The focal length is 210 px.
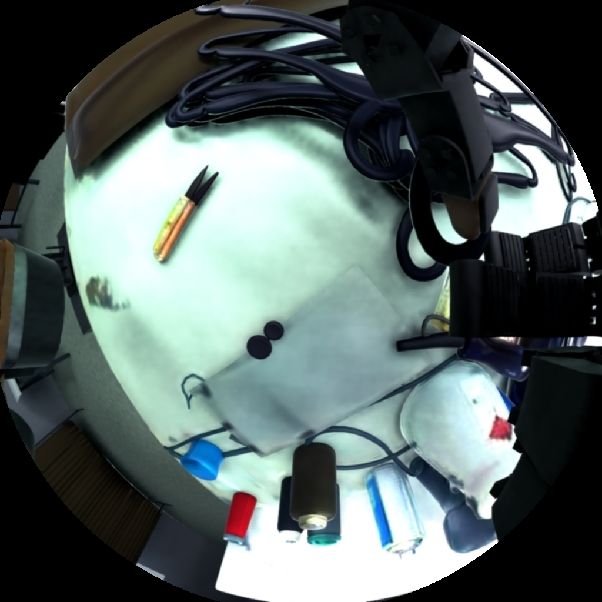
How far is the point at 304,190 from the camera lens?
16.0 centimetres

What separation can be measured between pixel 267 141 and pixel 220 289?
139 millimetres

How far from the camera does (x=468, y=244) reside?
0.079 metres

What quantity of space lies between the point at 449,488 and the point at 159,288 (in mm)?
373

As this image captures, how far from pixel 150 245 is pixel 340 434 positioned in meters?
0.286

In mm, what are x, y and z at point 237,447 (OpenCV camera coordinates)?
(-81, 185, 221)

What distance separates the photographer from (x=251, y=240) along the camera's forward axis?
0.559ft

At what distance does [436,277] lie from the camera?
0.153 metres

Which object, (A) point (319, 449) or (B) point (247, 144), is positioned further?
(A) point (319, 449)

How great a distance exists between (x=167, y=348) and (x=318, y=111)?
0.270m

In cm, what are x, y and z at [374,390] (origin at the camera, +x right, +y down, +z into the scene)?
(7.0, 8.4, 18.3)

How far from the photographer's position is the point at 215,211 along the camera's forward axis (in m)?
0.166

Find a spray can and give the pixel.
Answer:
(385, 499)

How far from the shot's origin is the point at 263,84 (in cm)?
11.5

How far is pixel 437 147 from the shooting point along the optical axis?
48 mm

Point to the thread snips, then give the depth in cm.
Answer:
[179, 215], 15.9 cm

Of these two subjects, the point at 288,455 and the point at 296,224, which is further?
the point at 288,455

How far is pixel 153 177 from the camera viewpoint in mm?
160

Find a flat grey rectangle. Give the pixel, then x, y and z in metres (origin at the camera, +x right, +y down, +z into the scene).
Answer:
(342, 377), at (0.037, 0.069, 0.181)
